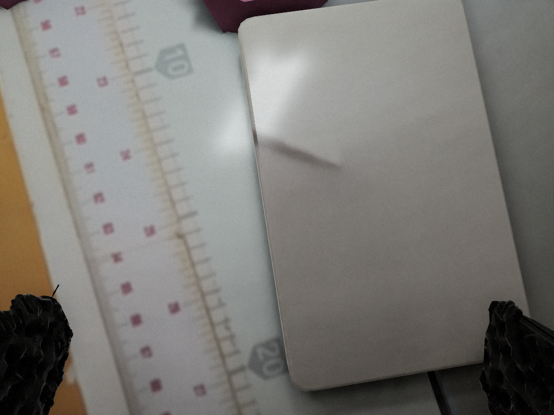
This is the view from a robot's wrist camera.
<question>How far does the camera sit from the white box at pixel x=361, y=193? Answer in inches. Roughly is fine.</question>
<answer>5 inches</answer>
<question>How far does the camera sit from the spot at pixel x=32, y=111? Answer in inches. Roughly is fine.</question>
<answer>6 inches</answer>
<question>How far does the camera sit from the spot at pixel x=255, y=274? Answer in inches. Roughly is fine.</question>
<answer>6 inches</answer>
